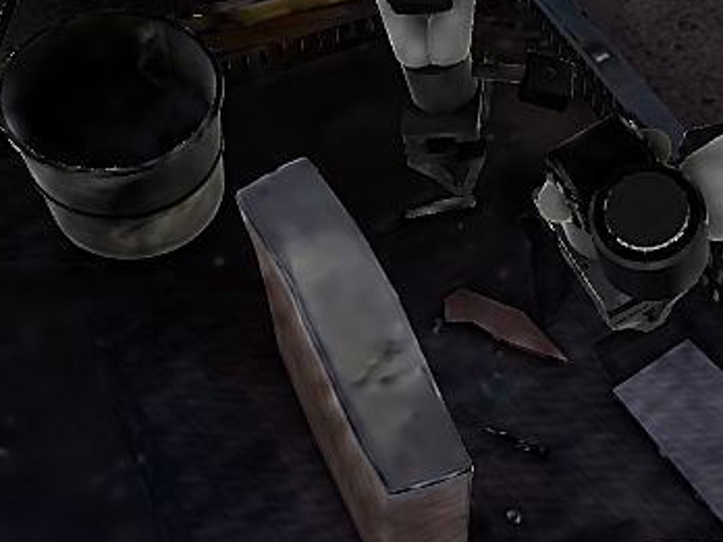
- distant one of the rectangular plate at (694, 408), the large rectangular block at (320, 337): rectangular plate
- the metal bucket at (152, 111) range from camera (metres): 1.4
- camera-nearest of point (568, 17) and point (634, 63): point (568, 17)
- farther from camera (point (192, 11) vs point (298, 260)): point (192, 11)
